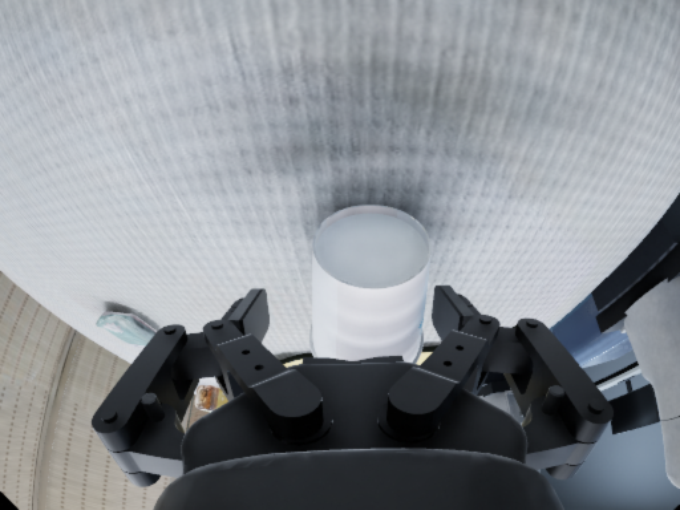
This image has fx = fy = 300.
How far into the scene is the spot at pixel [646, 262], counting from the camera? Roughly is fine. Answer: Approximately 8 in.
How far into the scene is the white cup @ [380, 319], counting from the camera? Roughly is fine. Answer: Approximately 5 in.
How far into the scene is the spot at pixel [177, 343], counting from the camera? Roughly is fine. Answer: Approximately 4 in.
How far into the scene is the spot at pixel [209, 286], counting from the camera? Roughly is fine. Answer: Approximately 8 in.
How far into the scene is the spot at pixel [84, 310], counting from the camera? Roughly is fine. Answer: Approximately 11 in.
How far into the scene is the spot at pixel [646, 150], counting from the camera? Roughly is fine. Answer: Approximately 4 in.
